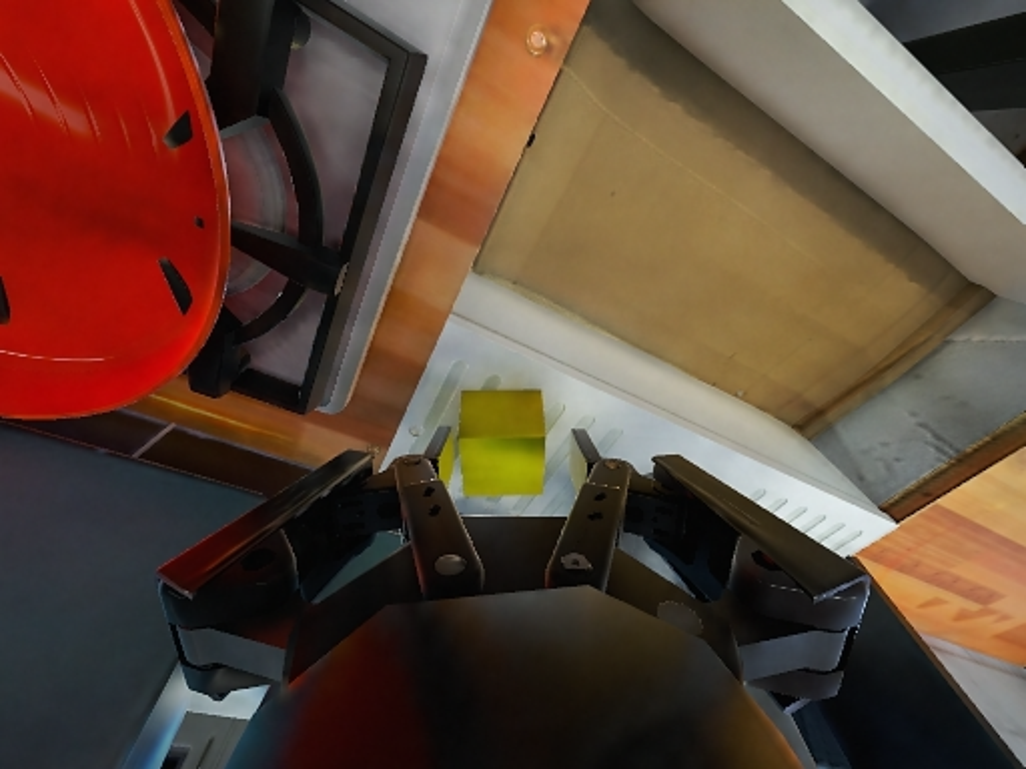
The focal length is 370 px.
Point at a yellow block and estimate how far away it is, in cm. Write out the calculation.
Position in the image: (505, 429)
Opposite edges: (500, 390), (503, 496)
Span in pixels = √((503 − 500)² + (496 − 390)²) = 106 px
Actual span ≈ 5.3 cm
Distance = focal length × actual span ÷ span in pixels = 370 × 5.3 ÷ 106 = 18.5 cm
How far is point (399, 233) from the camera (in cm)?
13.5
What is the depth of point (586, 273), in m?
0.25
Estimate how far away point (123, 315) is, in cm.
12.6
